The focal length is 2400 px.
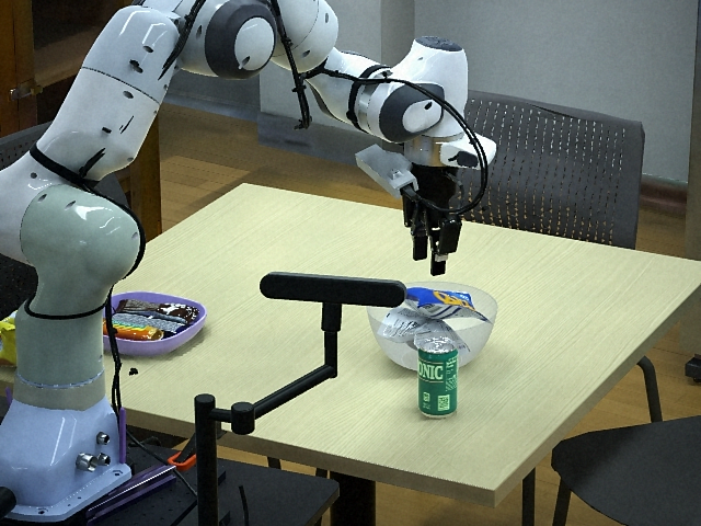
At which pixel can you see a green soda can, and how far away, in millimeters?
(436, 392), 3440 millimeters

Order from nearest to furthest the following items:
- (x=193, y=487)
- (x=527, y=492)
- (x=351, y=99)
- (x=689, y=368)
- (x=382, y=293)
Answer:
(x=382, y=293) < (x=193, y=487) < (x=351, y=99) < (x=527, y=492) < (x=689, y=368)

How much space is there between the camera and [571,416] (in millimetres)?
3472

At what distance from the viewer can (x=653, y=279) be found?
155.15 inches

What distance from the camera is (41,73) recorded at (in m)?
4.720

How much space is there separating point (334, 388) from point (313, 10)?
0.650 m

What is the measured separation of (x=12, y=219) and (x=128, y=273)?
160 millimetres

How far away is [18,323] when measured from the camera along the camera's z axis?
9.909 feet

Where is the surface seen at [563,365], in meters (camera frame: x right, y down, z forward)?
(0.322, 0.155, 3.629)

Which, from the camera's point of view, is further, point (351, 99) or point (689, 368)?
point (689, 368)

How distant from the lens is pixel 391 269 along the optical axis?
399.5cm

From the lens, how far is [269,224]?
4194 millimetres

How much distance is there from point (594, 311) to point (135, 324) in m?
0.728

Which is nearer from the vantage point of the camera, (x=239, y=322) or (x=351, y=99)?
(x=351, y=99)

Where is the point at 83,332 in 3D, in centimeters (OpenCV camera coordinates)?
(-33.4, 8.7, 300.6)

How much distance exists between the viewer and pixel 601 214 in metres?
4.307

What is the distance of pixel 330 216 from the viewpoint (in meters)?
4.227

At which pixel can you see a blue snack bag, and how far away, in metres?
[452, 300], 3.599 metres

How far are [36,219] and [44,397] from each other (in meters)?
0.236
